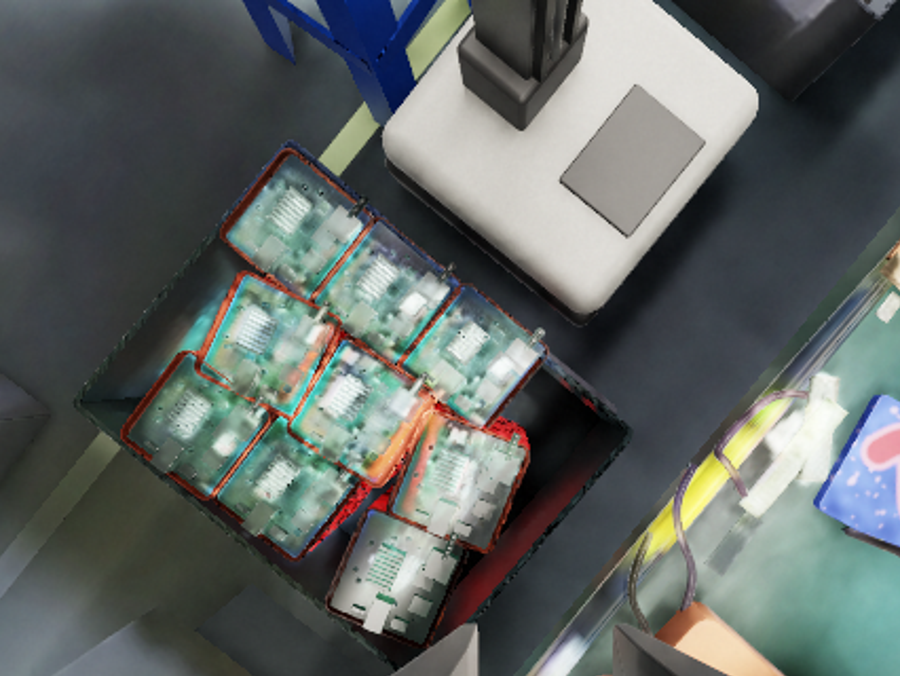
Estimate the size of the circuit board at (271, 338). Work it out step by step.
Real span ≈ 12.0 cm
Endpoints: (244, 397), (291, 298)
Span in pixels = sqrt((291 - 244)^2 + (397 - 298)^2) = 110 px
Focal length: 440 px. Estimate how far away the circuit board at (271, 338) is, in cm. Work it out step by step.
Depth = focal length * real span / span in pixels = 440 * 12.0 / 110 = 48.0 cm
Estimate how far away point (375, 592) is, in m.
0.502
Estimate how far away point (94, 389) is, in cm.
51.2
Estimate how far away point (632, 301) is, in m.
0.926
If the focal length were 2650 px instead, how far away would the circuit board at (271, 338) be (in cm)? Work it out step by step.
Depth = focal length * real span / span in pixels = 2650 * 12.0 / 110 = 289.1 cm
